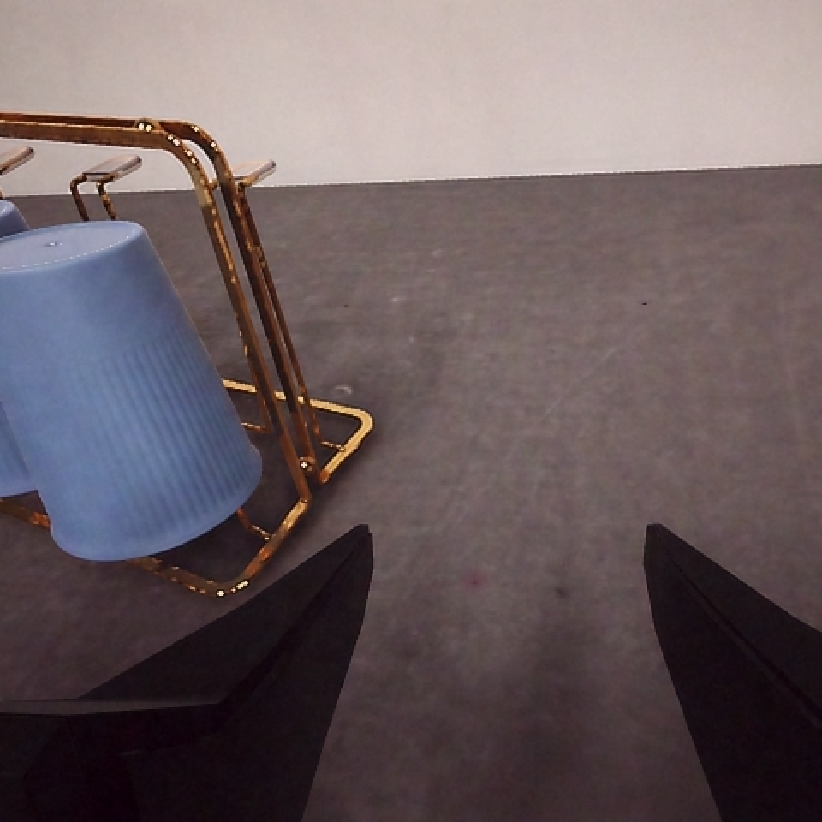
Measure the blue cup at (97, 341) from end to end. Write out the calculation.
True size: about 12.3 cm
Endpoints: (53, 226), (176, 547)
Apparent size = sqrt((176 - 53)^2 + (547 - 226)^2) = 344 px
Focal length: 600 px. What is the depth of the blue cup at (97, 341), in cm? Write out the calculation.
Depth = focal length * true size / apparent size = 600 * 12.3 / 344 = 21.5 cm
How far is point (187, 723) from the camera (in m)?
0.06
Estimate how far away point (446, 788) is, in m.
0.20
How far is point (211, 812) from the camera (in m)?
0.07
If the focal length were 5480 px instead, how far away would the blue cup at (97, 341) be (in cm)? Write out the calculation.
Depth = focal length * true size / apparent size = 5480 * 12.3 / 344 = 195.9 cm
